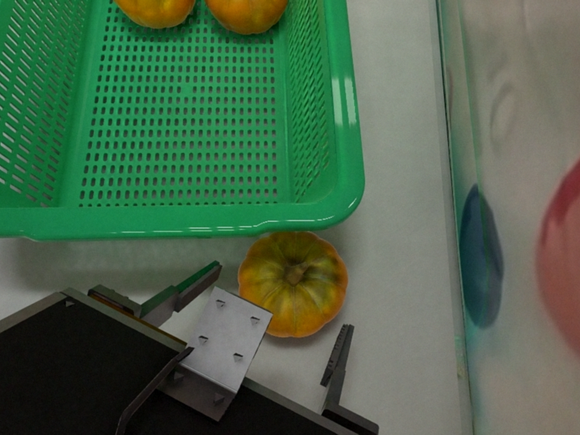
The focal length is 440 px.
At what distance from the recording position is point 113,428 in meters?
0.148

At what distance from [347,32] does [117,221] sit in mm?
206

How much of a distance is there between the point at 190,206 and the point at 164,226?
0.064 feet

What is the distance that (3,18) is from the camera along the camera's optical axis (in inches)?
12.47

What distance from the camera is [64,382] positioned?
158 mm

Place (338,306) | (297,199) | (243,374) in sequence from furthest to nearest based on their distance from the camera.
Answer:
(297,199) → (338,306) → (243,374)

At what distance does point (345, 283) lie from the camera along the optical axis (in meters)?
0.317

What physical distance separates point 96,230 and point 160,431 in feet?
0.462

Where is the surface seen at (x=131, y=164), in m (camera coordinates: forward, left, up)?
(0.381, 0.135, 0.045)

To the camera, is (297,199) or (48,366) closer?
(48,366)

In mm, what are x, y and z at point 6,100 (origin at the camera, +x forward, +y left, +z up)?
(313, 197, 82)

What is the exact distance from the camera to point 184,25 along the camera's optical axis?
438mm

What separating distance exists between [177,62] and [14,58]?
0.452 feet

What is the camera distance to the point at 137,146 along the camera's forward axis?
387 millimetres

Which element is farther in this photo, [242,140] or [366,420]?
[242,140]

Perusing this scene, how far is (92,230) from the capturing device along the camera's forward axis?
0.258 metres

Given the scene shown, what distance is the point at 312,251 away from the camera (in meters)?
0.312

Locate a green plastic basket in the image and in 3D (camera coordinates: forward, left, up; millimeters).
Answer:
[302,66], at (373, -10, 127)
